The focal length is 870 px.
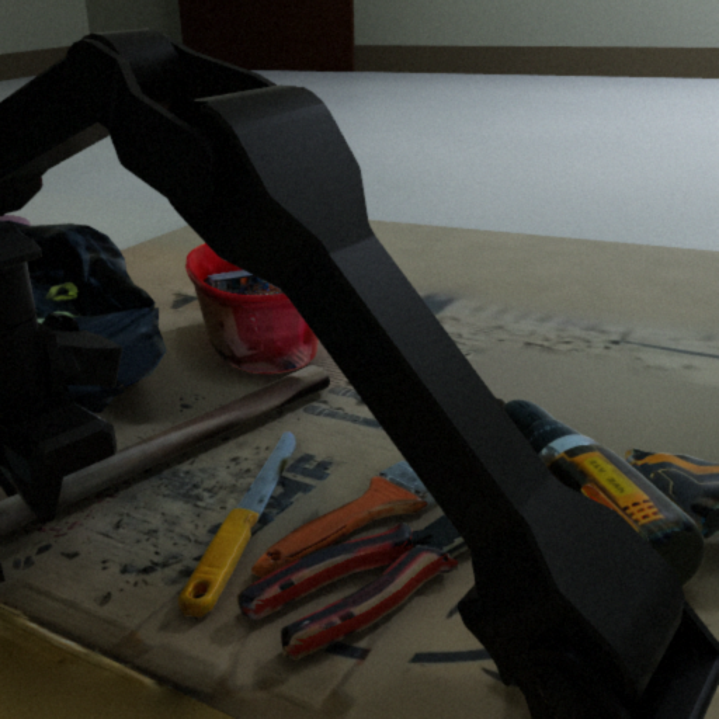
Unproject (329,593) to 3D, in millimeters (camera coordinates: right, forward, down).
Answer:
(-20, 575, 155)

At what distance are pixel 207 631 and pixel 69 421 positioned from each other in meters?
0.163

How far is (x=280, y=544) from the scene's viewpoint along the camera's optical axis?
0.604 meters

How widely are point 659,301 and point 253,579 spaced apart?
67.6 centimetres

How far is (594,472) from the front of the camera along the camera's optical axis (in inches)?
23.02

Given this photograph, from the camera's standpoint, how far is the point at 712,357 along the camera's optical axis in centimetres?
90.1

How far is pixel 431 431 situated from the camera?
37.1 centimetres

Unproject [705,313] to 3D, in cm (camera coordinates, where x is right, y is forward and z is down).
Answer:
(40.6, 101.4, -5.3)

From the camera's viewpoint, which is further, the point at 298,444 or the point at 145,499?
the point at 298,444

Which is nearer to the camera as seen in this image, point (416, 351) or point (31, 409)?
point (416, 351)

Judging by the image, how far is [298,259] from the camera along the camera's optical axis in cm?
37.9

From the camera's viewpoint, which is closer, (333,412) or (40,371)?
(40,371)

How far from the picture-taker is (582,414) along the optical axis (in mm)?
794

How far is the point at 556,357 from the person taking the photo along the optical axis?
91.2 cm

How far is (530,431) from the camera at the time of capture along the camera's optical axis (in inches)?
26.04

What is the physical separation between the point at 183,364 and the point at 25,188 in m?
0.398

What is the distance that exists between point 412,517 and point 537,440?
0.110 meters
